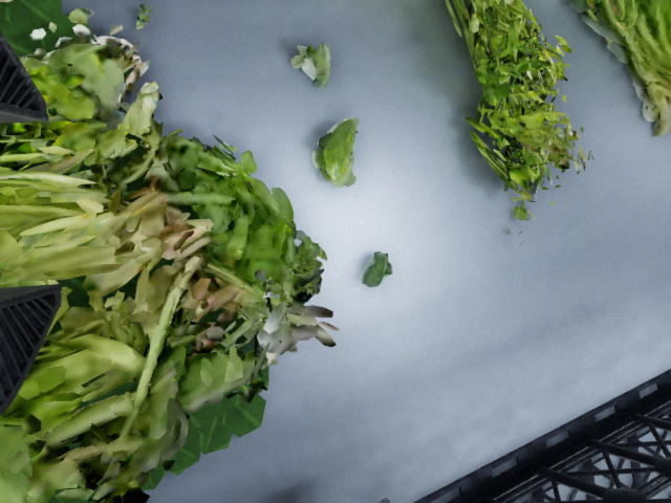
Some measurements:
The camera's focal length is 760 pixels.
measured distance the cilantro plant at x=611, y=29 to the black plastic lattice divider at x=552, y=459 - 25 cm
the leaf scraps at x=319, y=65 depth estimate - 34 cm
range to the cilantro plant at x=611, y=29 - 44 cm
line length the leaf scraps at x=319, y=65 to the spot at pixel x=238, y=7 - 4 cm
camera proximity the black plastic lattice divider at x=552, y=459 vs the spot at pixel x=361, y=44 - the spot at pixel x=361, y=44
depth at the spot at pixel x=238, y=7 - 33 cm
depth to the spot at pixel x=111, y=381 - 25 cm
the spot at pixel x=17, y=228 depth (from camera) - 24 cm
